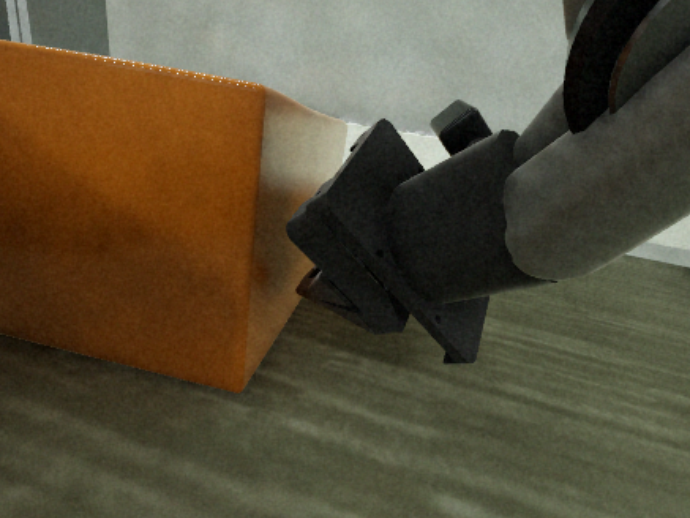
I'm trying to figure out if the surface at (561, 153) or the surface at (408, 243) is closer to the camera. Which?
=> the surface at (561, 153)
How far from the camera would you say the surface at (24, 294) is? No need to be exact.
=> 0.19 meters
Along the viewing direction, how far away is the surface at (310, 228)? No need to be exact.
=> 0.13 meters
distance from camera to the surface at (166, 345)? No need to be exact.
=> 0.19 meters
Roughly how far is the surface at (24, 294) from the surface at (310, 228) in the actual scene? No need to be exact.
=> 0.18 meters
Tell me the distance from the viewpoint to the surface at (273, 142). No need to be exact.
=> 0.16 meters
